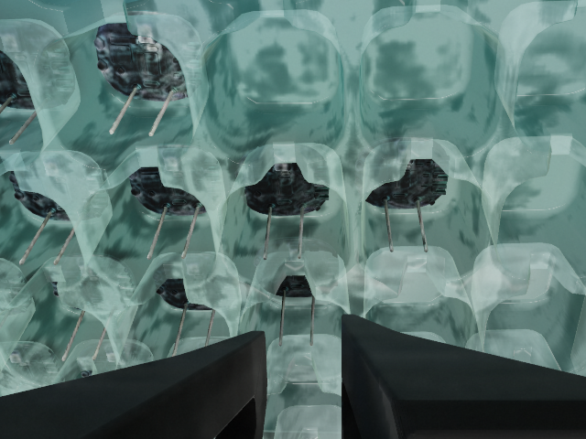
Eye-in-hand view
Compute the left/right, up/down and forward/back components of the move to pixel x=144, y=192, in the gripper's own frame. It's 44 mm left, 21 mm up and 46 mm forward in the gripper's frame.
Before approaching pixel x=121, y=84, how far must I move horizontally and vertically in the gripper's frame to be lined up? The in-plane displacement from the gripper axis to pixel x=121, y=84 amounts to 44 mm left and 49 mm up.
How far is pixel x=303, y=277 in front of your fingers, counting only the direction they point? About 53 mm.
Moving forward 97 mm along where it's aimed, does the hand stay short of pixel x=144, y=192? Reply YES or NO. NO.
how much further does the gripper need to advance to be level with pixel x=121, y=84 Around 39 mm to go.
